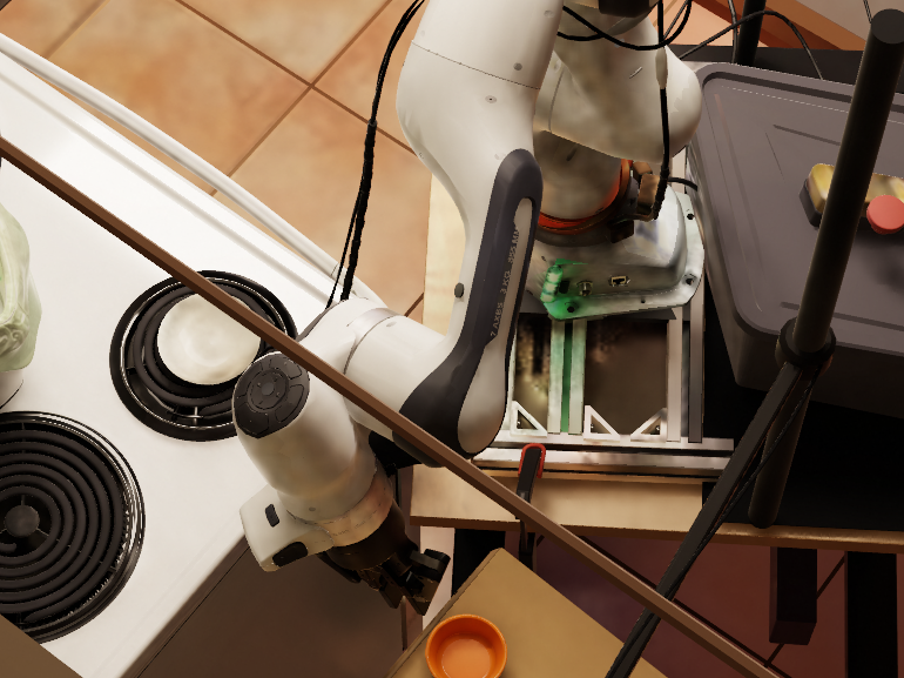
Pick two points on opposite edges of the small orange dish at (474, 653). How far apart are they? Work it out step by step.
Real span ≈ 7.7 cm
Edges: (424, 653), (506, 653)
Apparent span = 506 − 424 = 82 px
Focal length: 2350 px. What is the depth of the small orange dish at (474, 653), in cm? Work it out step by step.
Depth = focal length × real span / apparent span = 2350 × 7.7 / 82 = 220.7 cm
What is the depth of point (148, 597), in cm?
225.8
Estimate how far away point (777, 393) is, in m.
2.093
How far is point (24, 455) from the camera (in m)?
2.308
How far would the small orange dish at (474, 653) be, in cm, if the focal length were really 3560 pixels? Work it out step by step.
Depth = focal length × real span / apparent span = 3560 × 7.7 / 82 = 334.3 cm
